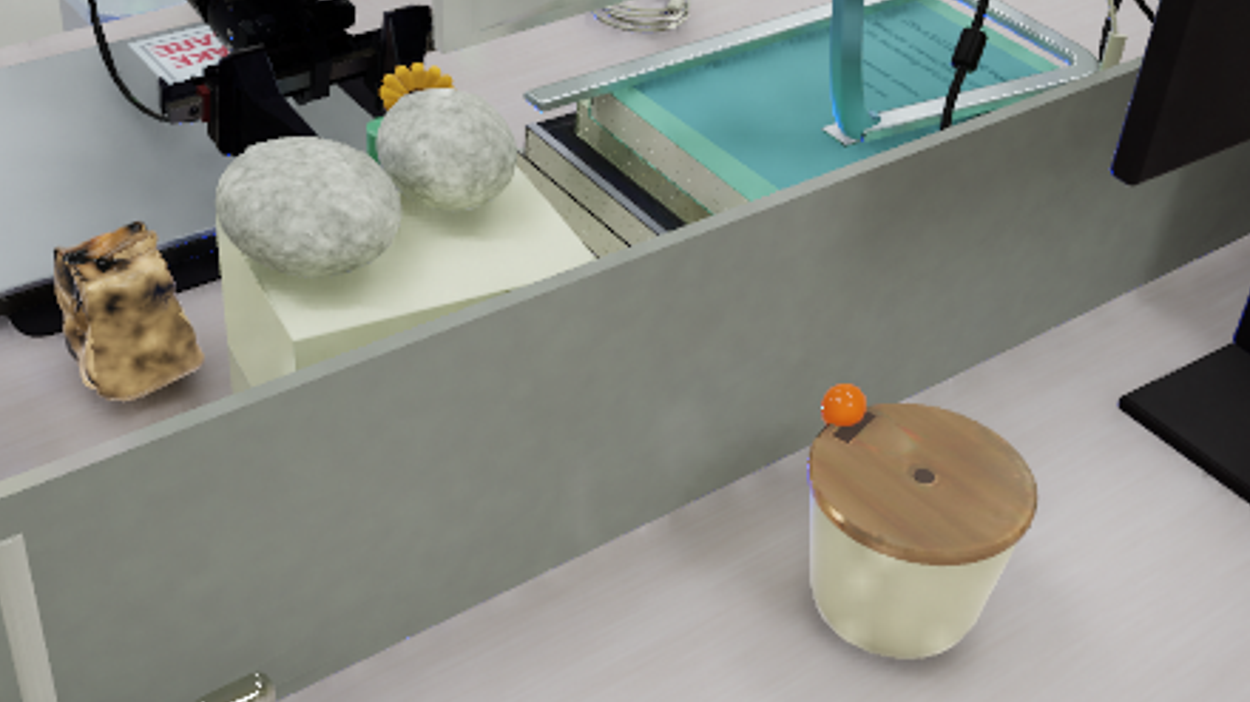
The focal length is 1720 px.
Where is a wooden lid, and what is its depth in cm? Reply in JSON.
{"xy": [899, 456], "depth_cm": 77.3}
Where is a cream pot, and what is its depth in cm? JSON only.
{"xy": [953, 603], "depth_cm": 75.6}
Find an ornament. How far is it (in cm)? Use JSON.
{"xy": [461, 149], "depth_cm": 78.7}
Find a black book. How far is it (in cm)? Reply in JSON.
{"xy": [598, 174], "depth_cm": 99.9}
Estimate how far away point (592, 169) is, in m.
1.004
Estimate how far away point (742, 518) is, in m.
0.855
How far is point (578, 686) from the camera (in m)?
0.763
